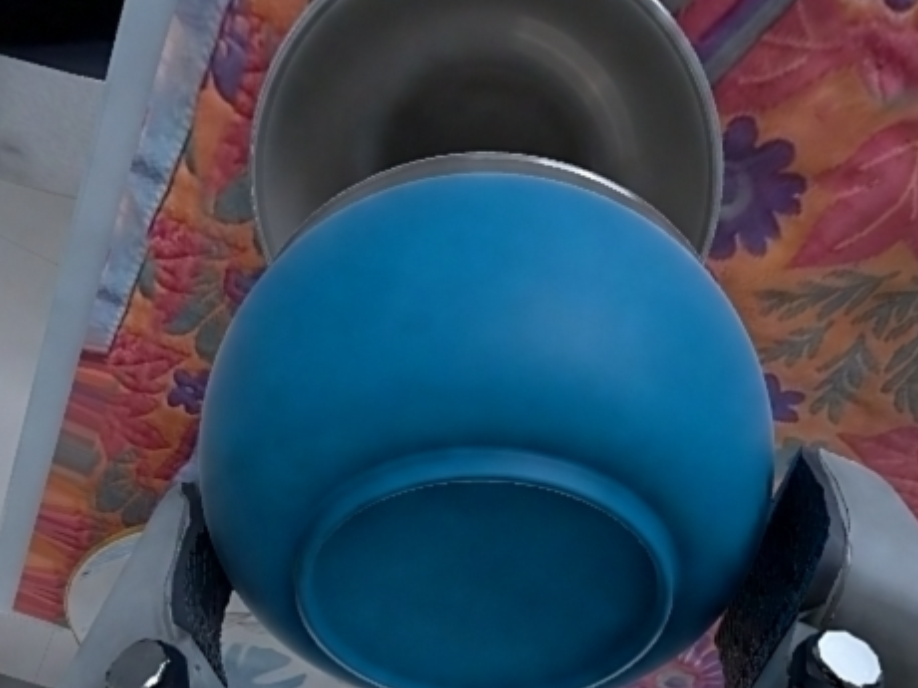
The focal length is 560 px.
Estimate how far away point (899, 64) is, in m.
0.178
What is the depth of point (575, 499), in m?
0.083
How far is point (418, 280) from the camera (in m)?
0.079
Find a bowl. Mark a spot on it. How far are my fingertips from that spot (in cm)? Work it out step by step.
Where the fingertips would meet: pixel (485, 455), depth: about 13.1 cm
Bowl: pixel (555, 359), depth: about 7.5 cm
Forward = object depth - fingertip depth = 7.5 - 13.1 = -5.6 cm
Right of the fingertips: about 0.9 cm
Down from the fingertips: about -1.9 cm
Total distance = sqrt(forward^2 + right^2 + down^2) = sqrt((-5.6)^2 + 0.9^2 + (-1.9)^2) = 6.0 cm
